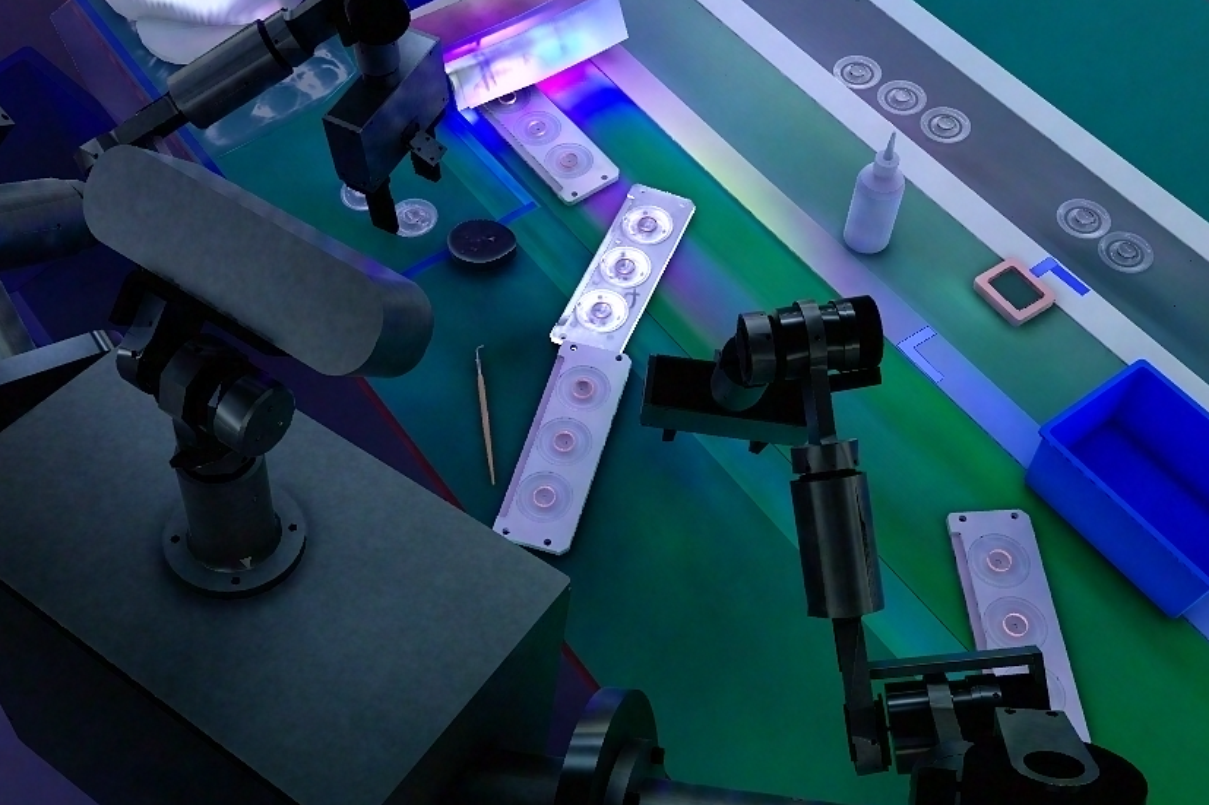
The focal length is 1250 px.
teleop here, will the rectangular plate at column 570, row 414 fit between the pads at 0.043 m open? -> no
